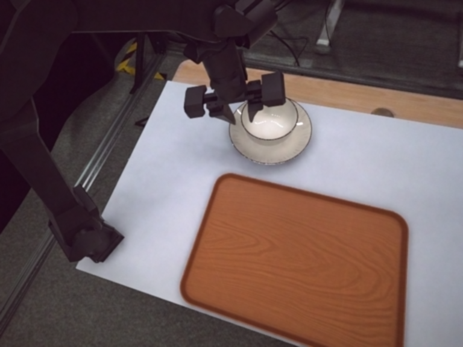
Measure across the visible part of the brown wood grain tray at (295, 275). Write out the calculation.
Actual size ~ 38.2 cm
Edge pixels: (194, 241), (406, 292)
Size in the image = sqrt((406 - 194)**2 + (292 - 241)**2) = 218 px
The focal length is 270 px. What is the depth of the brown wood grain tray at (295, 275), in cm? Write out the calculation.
Distance from the camera = focal length * actual size / size in the image = 270 * 38.2 / 218 = 47.3 cm
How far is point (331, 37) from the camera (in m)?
1.606
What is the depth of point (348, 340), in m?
0.433
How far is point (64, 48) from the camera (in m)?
1.294
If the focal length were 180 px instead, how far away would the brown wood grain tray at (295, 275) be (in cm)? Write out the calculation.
Distance from the camera = focal length * actual size / size in the image = 180 * 38.2 / 218 = 31.5 cm
